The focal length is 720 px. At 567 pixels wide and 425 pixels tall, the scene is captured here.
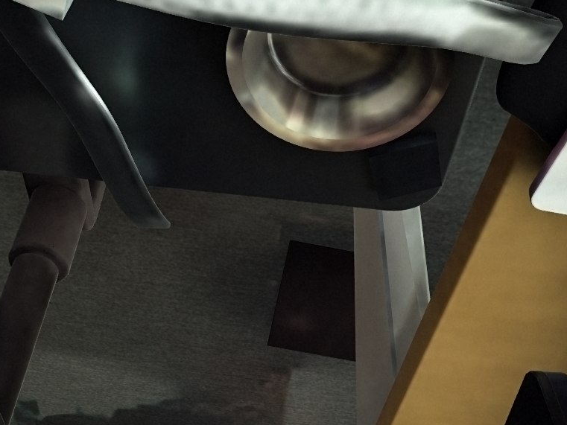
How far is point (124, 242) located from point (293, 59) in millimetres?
1279

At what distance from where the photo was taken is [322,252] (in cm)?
143.5

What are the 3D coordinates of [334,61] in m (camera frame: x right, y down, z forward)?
(0.017, -0.050, 0.238)

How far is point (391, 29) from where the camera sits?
0.192m

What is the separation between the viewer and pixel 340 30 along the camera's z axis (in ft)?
0.617

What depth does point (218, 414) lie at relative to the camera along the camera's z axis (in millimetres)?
1960

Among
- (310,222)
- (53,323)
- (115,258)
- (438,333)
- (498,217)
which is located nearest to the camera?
(498,217)

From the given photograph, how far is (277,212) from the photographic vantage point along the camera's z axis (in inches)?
53.88

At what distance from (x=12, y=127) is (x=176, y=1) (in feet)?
0.405

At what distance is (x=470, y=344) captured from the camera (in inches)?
16.72

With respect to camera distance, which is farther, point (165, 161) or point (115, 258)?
point (115, 258)

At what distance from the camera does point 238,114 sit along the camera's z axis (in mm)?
259

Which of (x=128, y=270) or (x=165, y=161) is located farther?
(x=128, y=270)

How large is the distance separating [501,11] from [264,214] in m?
1.186

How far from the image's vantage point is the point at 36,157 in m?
0.281

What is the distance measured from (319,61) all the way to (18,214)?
1.315 metres

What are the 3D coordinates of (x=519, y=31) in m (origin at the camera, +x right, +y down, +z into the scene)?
(0.065, -0.050, 0.200)

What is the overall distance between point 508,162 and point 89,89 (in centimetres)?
19.5

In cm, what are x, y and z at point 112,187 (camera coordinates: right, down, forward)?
(-6.1, -0.9, 25.4)

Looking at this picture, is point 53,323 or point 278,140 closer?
point 278,140

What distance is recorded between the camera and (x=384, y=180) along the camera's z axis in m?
0.271

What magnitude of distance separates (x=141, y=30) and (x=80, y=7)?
21 millimetres

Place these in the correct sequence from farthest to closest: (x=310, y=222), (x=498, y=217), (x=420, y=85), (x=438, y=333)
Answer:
(x=310, y=222)
(x=438, y=333)
(x=498, y=217)
(x=420, y=85)
